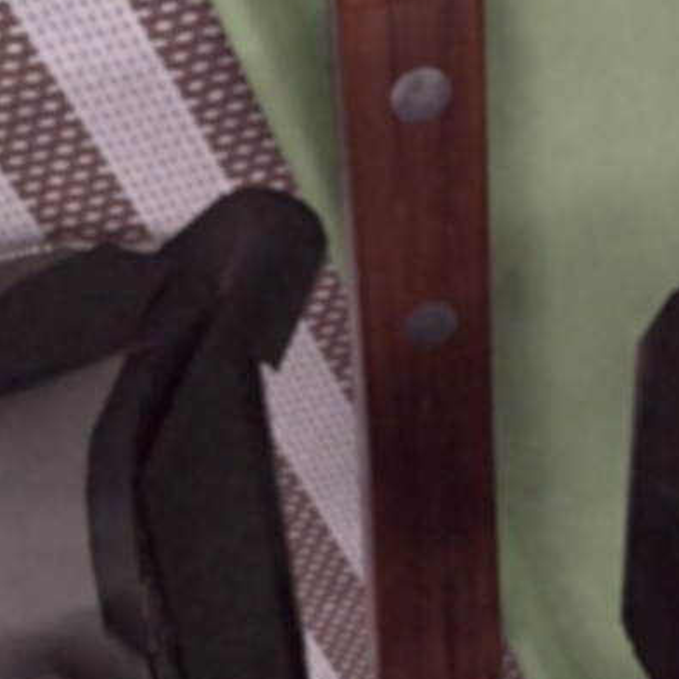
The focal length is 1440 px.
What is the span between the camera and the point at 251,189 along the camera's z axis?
0.098 m

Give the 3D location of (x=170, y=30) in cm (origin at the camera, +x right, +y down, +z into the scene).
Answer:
(-1.7, -3.1, 14.4)

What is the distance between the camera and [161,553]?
9.1 cm

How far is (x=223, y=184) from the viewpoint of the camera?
0.158 meters

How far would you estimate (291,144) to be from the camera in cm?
13.5

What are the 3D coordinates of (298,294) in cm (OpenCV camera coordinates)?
(-0.3, -0.3, 10.1)

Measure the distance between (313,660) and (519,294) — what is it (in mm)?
84

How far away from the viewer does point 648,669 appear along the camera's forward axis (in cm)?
11.8

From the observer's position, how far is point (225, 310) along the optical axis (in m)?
0.096

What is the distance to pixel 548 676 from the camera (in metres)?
0.199

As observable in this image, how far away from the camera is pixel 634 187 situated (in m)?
0.151

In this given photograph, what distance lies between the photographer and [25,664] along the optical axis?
86mm

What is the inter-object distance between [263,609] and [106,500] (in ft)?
0.105

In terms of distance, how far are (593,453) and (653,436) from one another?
0.233 ft

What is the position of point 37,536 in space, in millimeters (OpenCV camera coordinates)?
(-17, 11, 84)
